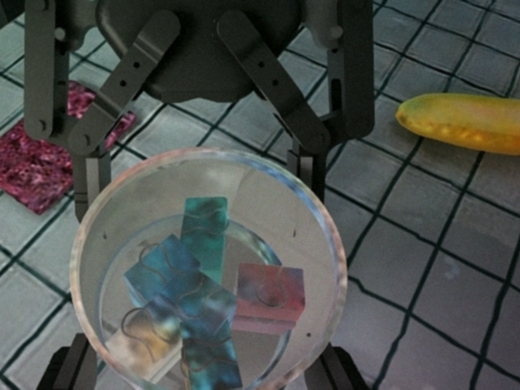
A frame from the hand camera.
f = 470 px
As viewed from the wrist camera, by how much is the yellow banana above or below the gripper's line?
a) up by 8.4 cm
b) down by 8.4 cm
a)
Relative to the gripper, how far over to the left or right is the yellow banana?
a) left by 17.7 cm
b) right by 17.7 cm
b)
Suppose you drive the end effector forward by 27 cm. Would you still come up short of the yellow banana?
a) Yes
b) No
b)
